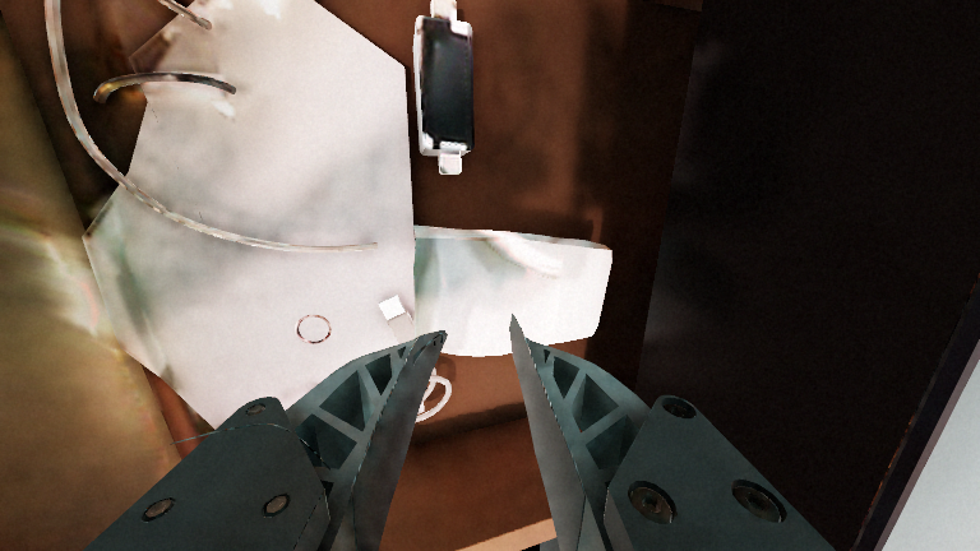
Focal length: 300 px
**Give the along-axis distance from the fingertip plane to pixel (710, 33). Answer in a sentence.**
The approach-axis offset between the TCP and pixel (710, 33) is 0.011 m.

**How should the TCP move, along its own three axes, to reach pixel (347, 346)? Answer in a sentence.**
Using the gripper's own axes, the move from the fingertips to pixel (347, 346) is 0.085 m to the left, 0.042 m down and 0.061 m forward.

**Robot, how far up or down in your own frame do you need to shift to line up with pixel (285, 389)? Answer in a sentence.**
From the hand camera's perspective, pixel (285, 389) is offset from the gripper centerline by 0.068 m down.

**if the hand moves 0.1 m straight ahead, does it still fall short of pixel (285, 389)
Yes or no?**
no

**Test item: indicate whether pixel (285, 389) is located left or right of the gripper. Answer in a sentence.**
To line up with pixel (285, 389), the gripper must shift left.

**Up or down, and how much, to bring the fingers in line with pixel (710, 33) in the wrist camera picture? Answer in a sentence.**
In the tool frame, the up-or-down offset from the tool line to pixel (710, 33) is 0.111 m up.

**Please report the left/right offset of pixel (710, 33) from the gripper. Answer in a sentence.**
The left/right displacement of pixel (710, 33) relative to the tool tip is 0.085 m to the right.

